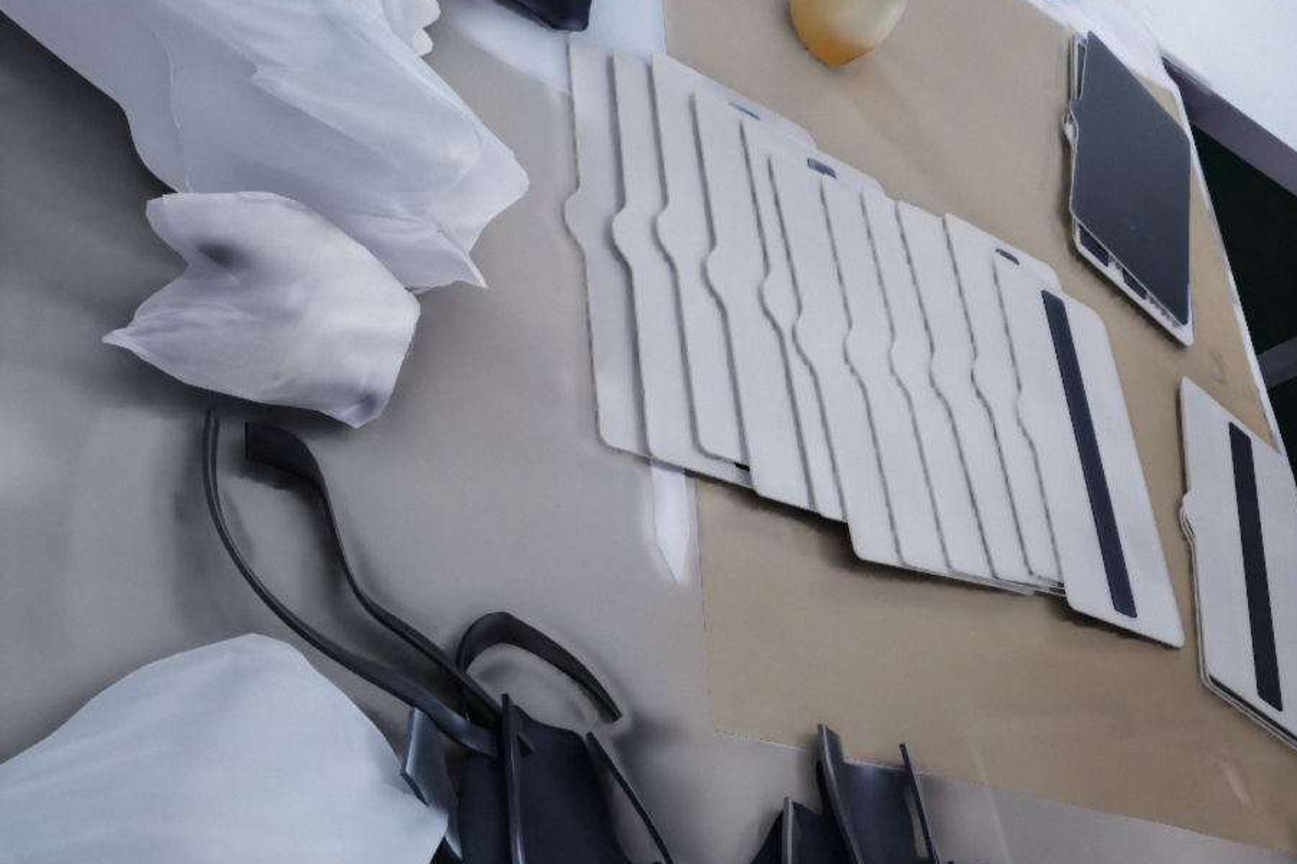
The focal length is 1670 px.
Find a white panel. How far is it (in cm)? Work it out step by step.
Location: (1127, 582)
Endpoints: (1037, 276), (1127, 629)
Size in pixels = √((1127 - 1037)² + (629 - 276)²) = 364 px
True size ≈ 28.0 cm
Depth = focal length × true size / size in pixels = 1670 × 28.0 / 364 = 128.5 cm
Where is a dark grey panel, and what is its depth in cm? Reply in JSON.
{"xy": [1149, 173], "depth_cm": 153.0}
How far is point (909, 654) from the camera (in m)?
0.993
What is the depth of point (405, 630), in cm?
73.0
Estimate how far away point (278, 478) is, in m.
0.738
